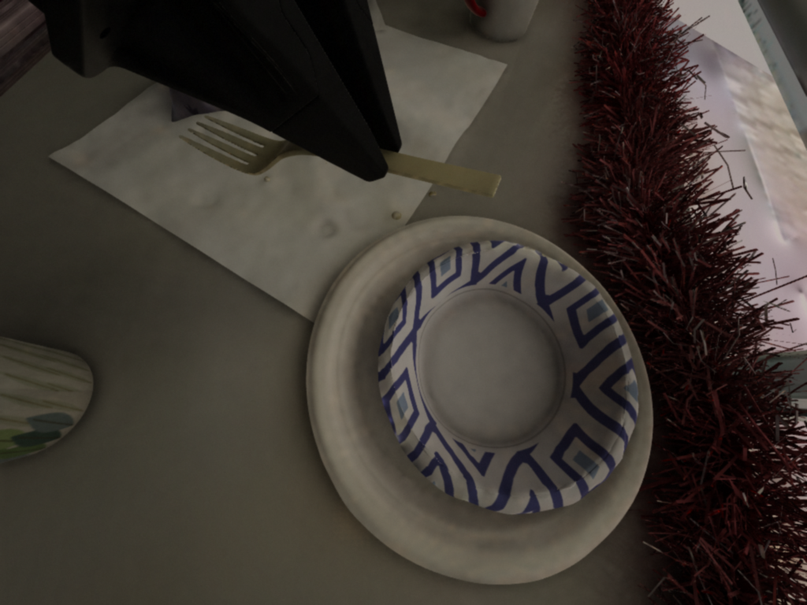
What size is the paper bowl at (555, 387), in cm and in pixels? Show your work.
Physical size: about 14.5 cm
Edge pixels: (384, 329), (633, 428)
Size in pixels = sqrt((633 - 384)^2 + (428 - 329)^2) = 268 px
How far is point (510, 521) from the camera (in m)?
0.144
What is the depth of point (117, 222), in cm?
19.9
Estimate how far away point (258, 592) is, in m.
0.135
